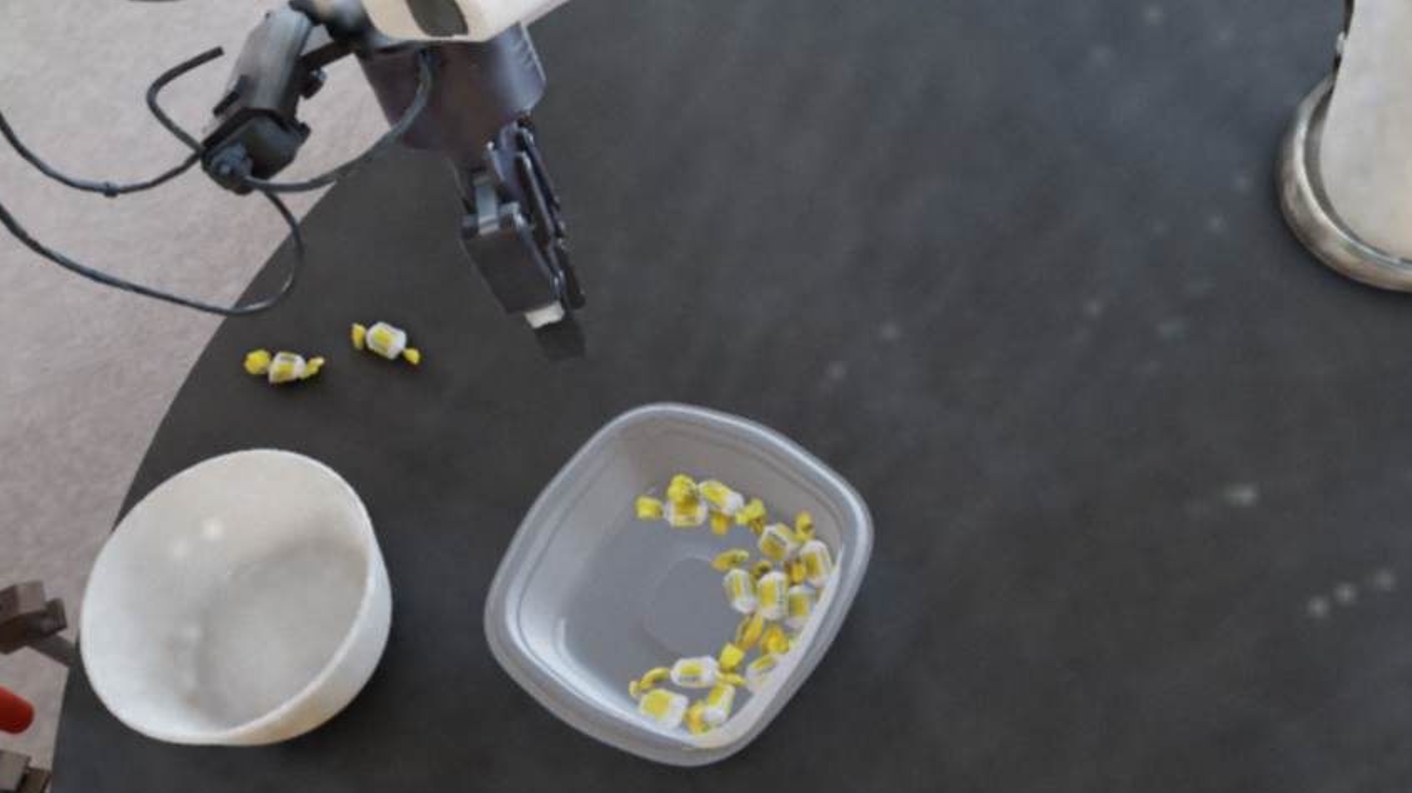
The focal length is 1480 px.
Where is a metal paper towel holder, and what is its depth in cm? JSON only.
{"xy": [1332, 231], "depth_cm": 78.1}
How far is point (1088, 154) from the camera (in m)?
0.858
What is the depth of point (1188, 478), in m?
0.760
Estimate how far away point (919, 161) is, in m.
0.881
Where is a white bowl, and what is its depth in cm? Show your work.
Position in the image: (201, 575)
Opposite edges: (83, 597), (390, 597)
Size in the image = 390 − 83 = 307 px
True size ≈ 16.3 cm
Depth = focal length × true size / size in the image = 1480 × 16.3 / 307 = 78.6 cm
